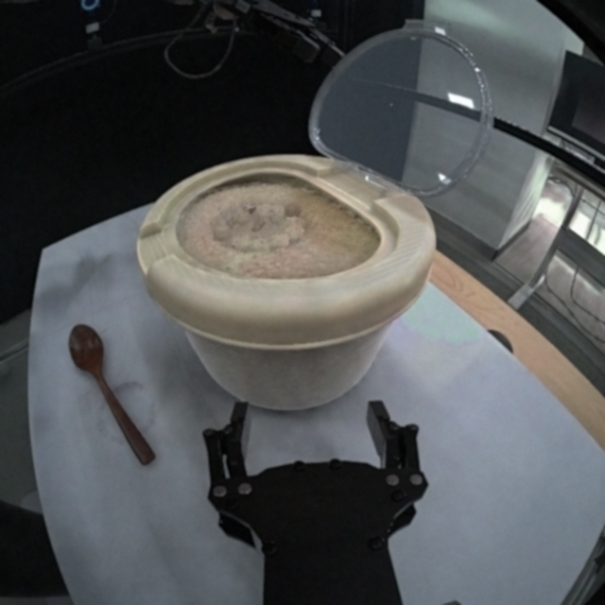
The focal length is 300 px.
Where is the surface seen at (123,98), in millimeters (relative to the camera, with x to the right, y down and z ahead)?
(-733, -833, 880)

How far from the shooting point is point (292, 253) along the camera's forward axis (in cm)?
16.6

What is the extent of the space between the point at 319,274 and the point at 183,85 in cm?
134.8

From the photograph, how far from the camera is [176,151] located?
3.913 feet

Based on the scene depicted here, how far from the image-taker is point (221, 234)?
0.588ft

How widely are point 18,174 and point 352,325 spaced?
147.2 cm

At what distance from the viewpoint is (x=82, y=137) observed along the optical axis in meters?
0.881

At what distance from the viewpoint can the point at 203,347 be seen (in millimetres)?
183

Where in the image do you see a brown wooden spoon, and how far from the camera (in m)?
(82, 352), 0.267 m

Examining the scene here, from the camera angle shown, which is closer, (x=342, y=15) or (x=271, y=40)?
(x=271, y=40)

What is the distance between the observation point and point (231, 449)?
0.419ft

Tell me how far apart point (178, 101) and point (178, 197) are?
123.2 cm

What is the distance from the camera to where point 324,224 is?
0.187 meters

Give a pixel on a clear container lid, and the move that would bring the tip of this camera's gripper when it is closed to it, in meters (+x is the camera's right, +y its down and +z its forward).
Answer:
[401, 142], offset (0.064, -0.176, 0.007)

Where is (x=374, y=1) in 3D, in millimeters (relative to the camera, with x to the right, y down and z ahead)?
(306, -1272, 790)

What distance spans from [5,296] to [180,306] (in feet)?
5.688

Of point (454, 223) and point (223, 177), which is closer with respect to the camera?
point (223, 177)

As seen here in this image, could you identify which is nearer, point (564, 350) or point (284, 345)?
point (284, 345)

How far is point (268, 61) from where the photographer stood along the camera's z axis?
1.102 meters
